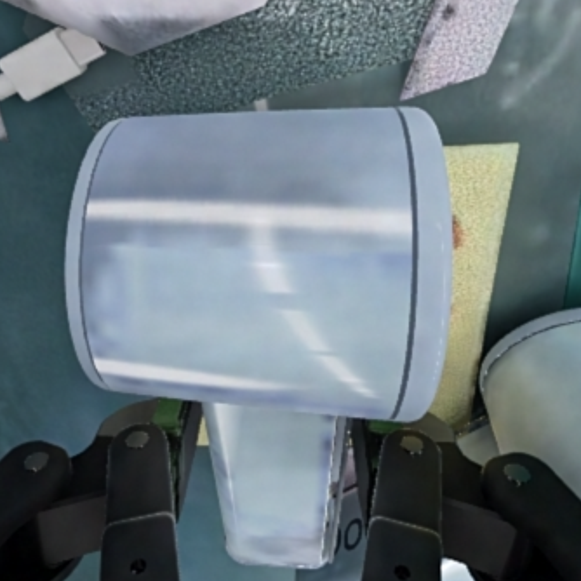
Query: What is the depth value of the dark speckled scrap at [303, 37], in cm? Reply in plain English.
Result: The dark speckled scrap at [303, 37] appears at a camera distance of 11.7 cm.
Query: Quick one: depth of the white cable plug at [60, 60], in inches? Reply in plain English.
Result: Looking through the camera, the white cable plug at [60, 60] is about 4.5 in away.
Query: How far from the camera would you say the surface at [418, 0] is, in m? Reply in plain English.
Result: From the lens, the surface at [418, 0] is about 0.112 m away.
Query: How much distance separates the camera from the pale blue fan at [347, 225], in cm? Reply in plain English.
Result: In camera coordinates, the pale blue fan at [347, 225] has a depth of 7.8 cm.
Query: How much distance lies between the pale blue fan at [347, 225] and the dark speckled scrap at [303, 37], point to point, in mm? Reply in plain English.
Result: The distance separating the pale blue fan at [347, 225] and the dark speckled scrap at [303, 37] is roughly 62 mm.
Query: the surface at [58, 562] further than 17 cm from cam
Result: no
